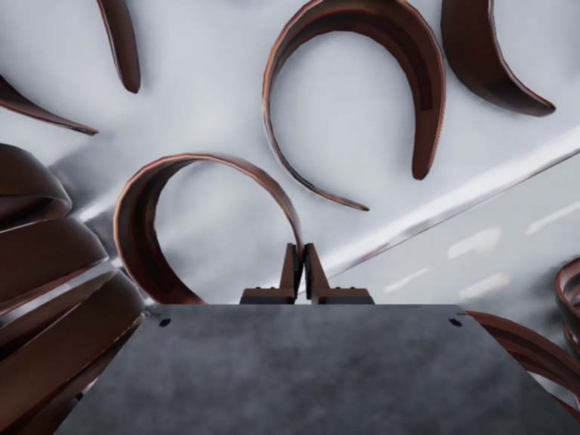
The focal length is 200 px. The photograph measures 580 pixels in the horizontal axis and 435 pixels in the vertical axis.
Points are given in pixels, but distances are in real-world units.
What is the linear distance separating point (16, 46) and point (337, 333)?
31.7cm

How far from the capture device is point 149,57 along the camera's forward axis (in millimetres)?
168

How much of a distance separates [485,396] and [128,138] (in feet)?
0.887

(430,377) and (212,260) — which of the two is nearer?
(430,377)

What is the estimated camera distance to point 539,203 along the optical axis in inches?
7.96

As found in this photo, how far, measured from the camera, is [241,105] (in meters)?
0.178

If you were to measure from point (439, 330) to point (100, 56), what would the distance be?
0.964ft

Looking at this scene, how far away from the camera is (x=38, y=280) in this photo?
125mm

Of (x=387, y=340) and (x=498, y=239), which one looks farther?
(x=498, y=239)

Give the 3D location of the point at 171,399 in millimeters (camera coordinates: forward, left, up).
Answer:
(61, 36, -55)

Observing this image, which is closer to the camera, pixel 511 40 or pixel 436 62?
pixel 436 62

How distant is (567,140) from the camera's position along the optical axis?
188mm

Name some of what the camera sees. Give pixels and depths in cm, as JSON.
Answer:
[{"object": "headband", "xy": [158, 279], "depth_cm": 17.3}]

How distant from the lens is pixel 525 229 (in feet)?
0.686

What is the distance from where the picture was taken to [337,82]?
0.174m

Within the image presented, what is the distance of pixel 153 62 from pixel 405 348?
255 millimetres

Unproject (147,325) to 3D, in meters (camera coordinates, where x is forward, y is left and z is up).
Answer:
(0.085, 0.059, -0.045)

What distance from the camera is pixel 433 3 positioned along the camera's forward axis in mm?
161
